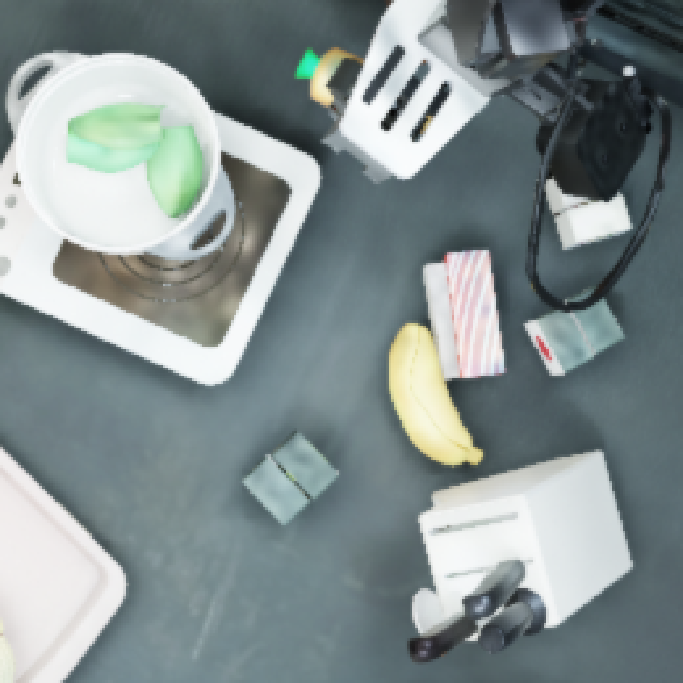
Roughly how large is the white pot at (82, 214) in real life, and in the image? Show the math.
True size ≈ 11.5 cm
Edges: (15, 156), (220, 156)
Size in the image = 220 - 15 = 205 px
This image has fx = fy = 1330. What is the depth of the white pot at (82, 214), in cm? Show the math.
Depth = focal length × true size / size in the image = 1330 × 11.5 / 205 = 74.6 cm
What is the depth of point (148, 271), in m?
0.800
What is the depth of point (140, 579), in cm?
80.9
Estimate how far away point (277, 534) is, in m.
0.819
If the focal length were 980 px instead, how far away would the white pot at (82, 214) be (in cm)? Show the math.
Depth = focal length × true size / size in the image = 980 × 11.5 / 205 = 55.0 cm
